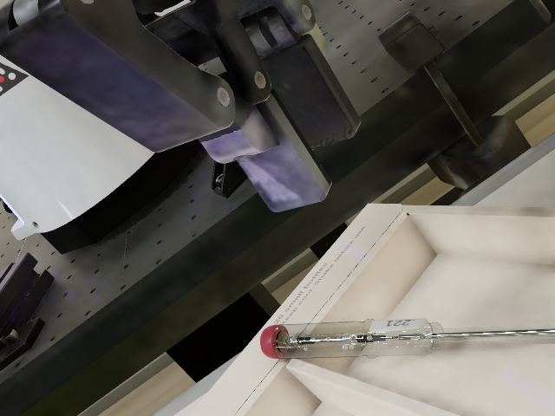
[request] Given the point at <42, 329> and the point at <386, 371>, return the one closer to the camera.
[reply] the point at <386, 371>
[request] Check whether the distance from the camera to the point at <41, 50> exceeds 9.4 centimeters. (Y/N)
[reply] Y
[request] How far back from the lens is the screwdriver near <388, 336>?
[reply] 30.3 centimeters
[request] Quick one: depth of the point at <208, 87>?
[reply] 20.5 centimeters
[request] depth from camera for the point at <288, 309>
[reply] 36.8 centimeters
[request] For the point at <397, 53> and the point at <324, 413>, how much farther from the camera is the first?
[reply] 10.3 centimeters
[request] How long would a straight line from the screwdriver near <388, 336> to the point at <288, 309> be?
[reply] 7.5 centimeters
